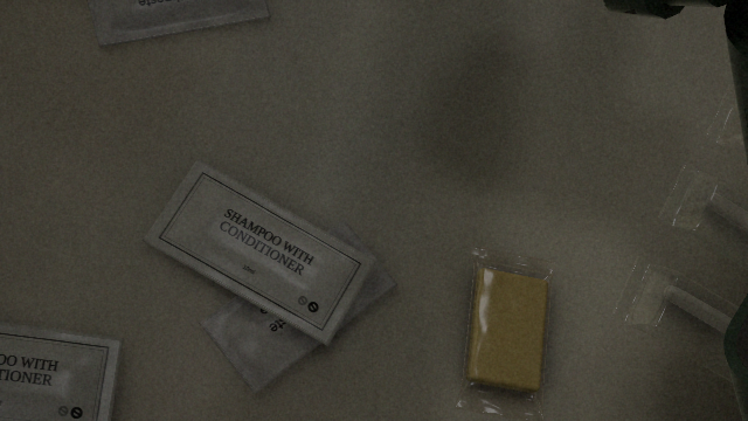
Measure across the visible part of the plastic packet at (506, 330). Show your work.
Physical span ≈ 7.7 cm
Edges: (498, 416), (515, 253)
Span in the image = sqrt((515 - 498)^2 + (416 - 253)^2) = 164 px
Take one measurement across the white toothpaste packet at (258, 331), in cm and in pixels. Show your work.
Physical span ≈ 3.9 cm
Edges: (232, 298), (287, 368)
Span in the image = sqrt((287 - 232)^2 + (368 - 298)^2) = 89 px
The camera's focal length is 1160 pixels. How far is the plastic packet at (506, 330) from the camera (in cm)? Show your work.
Distance from the camera = focal length * physical span / span in the image = 1160 * 7.7 / 164 = 54.5 cm
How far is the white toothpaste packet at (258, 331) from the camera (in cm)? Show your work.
Distance from the camera = focal length * physical span / span in the image = 1160 * 3.9 / 89 = 50.8 cm
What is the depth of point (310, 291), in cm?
51.2
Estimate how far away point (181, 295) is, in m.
0.507
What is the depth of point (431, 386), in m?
0.519
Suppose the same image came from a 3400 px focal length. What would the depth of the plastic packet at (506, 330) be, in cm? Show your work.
Distance from the camera = focal length * physical span / span in the image = 3400 * 7.7 / 164 = 159.6 cm
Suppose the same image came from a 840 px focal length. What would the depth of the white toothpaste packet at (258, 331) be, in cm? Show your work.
Distance from the camera = focal length * physical span / span in the image = 840 * 3.9 / 89 = 36.8 cm
